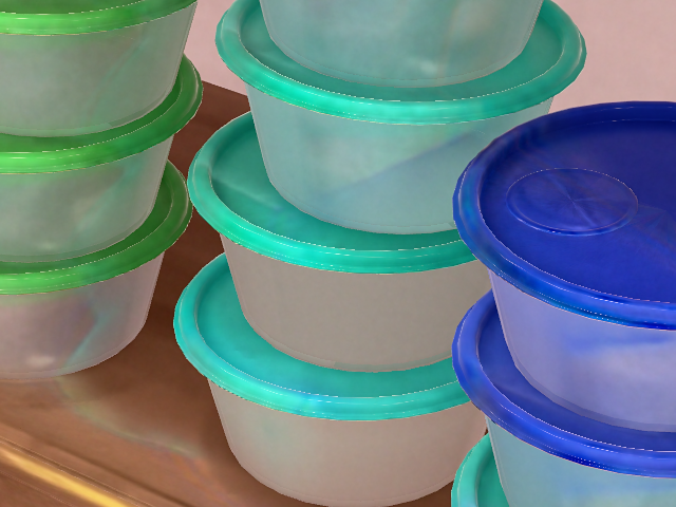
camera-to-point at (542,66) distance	1.150 m
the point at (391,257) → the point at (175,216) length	0.210 m
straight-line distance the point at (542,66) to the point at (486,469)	0.187 m
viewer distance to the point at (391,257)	1.126 m
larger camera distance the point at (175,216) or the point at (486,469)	the point at (175,216)
